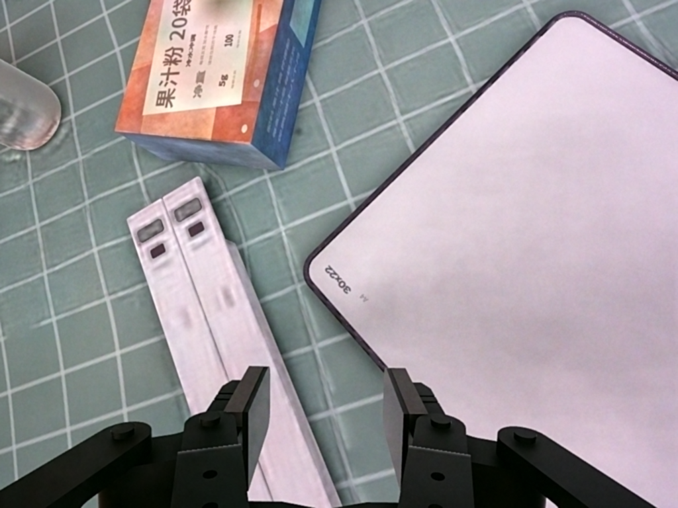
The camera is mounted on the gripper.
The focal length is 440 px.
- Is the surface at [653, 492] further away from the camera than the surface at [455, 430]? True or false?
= true
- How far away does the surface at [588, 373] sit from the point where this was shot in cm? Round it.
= 22
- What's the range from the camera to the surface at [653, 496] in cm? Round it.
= 21
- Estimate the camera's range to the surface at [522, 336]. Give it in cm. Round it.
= 23
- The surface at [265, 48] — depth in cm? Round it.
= 26
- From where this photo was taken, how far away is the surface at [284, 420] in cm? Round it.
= 25
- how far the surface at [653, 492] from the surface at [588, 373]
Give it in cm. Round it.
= 6
